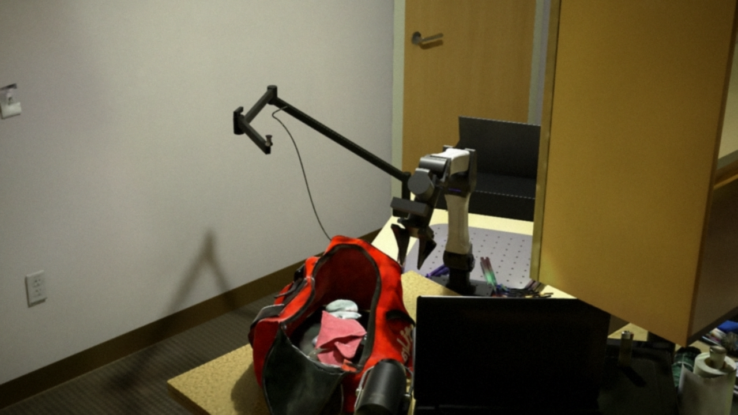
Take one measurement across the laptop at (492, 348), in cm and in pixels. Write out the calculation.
True size ≈ 35.7 cm
Endpoints: (412, 347), (605, 351)
Apparent size = √((605 - 412)² + (351 - 347)²) = 193 px
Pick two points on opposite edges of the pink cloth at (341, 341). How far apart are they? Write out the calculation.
True size ≈ 10.3 cm
Endpoints: (318, 335), (357, 346)
Apparent size = √((357 - 318)² + (346 - 335)²) = 41 px
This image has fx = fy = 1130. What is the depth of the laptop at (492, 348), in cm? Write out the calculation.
Distance from the camera = focal length · true size / apparent size = 1130 · 35.7 / 193 = 209.0 cm
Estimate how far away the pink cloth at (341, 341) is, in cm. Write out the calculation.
Distance from the camera = focal length · true size / apparent size = 1130 · 10.3 / 41 = 283.9 cm
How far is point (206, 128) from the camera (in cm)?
434.1
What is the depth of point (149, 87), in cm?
410.1
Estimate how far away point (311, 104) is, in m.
4.68
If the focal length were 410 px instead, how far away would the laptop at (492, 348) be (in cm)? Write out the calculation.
Distance from the camera = focal length · true size / apparent size = 410 · 35.7 / 193 = 75.8 cm
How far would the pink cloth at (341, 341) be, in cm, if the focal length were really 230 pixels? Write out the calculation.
Distance from the camera = focal length · true size / apparent size = 230 · 10.3 / 41 = 57.8 cm
